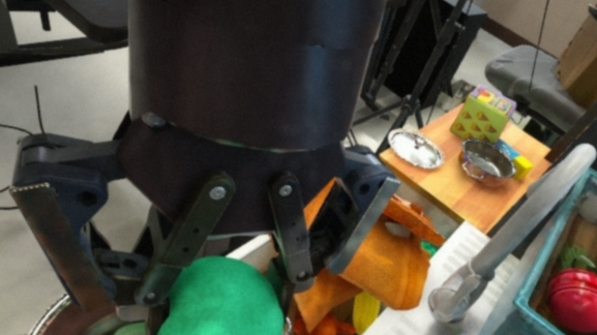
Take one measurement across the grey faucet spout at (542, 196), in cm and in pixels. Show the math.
Real span ≈ 15.1 cm
Endpoints: (471, 267), (593, 147)
Apparent span = √((593 − 471)² + (267 − 147)²) = 171 px
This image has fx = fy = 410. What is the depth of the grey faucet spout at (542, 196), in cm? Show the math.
Distance from the camera = focal length × real span / apparent span = 410 × 15.1 / 171 = 36.2 cm
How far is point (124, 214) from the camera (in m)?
1.09
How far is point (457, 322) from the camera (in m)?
0.46
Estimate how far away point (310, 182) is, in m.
0.17
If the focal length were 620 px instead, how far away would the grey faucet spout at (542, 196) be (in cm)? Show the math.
Distance from the camera = focal length × real span / apparent span = 620 × 15.1 / 171 = 54.7 cm
